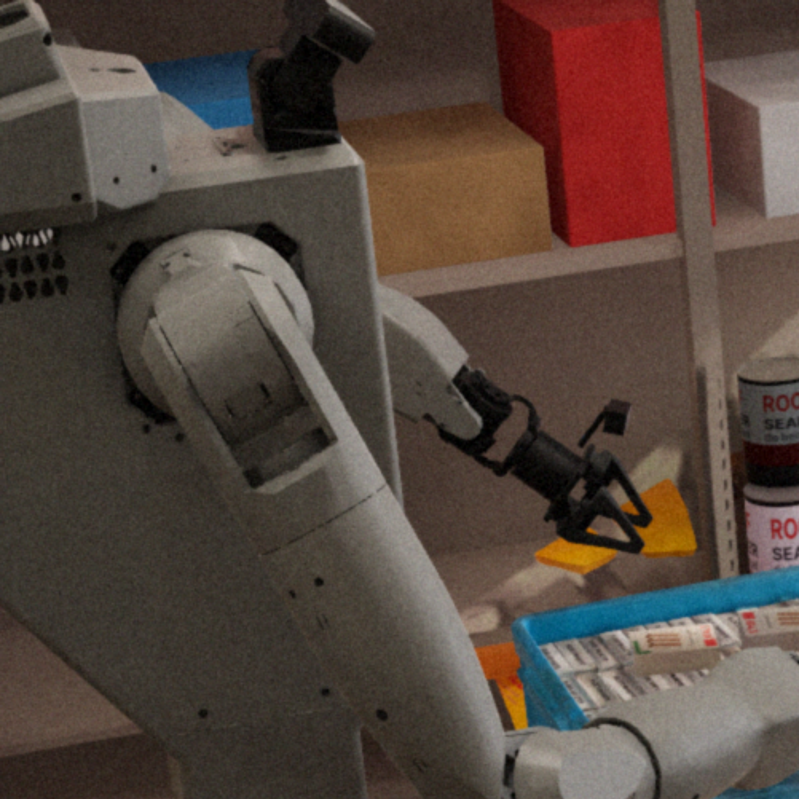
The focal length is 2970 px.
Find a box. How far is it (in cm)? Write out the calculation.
Pixel: (654, 645)
Endpoints: (631, 654), (718, 645)
Apparent span = √((718 - 631)² + (654 - 645)²) = 87 px
Physical span ≈ 9.1 cm
Depth = focal length × physical span / apparent span = 2970 × 9.1 / 87 = 310.7 cm
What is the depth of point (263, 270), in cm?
234.3
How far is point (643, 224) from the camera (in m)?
3.777
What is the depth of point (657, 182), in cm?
376.5
